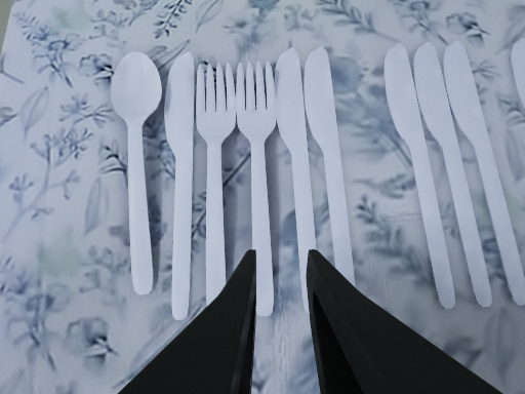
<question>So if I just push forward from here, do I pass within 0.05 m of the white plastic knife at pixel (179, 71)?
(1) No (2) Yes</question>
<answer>1</answer>
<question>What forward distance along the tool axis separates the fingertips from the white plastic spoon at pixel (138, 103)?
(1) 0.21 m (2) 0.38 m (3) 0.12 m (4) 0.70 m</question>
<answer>3</answer>
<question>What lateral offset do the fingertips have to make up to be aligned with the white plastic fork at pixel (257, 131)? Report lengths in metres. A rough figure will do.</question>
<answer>Left by 0.01 m</answer>
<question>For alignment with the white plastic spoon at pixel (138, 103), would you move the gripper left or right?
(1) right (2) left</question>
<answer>2</answer>
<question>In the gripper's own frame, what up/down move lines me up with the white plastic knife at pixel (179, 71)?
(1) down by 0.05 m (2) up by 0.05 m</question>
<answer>2</answer>
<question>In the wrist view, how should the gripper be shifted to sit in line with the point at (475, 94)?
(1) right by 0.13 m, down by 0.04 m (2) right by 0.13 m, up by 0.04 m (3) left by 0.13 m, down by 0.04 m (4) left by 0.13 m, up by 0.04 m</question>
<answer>2</answer>
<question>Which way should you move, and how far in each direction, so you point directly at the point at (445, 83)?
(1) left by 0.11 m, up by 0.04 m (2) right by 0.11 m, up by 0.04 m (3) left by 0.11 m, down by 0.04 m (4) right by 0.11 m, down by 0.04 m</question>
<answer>2</answer>
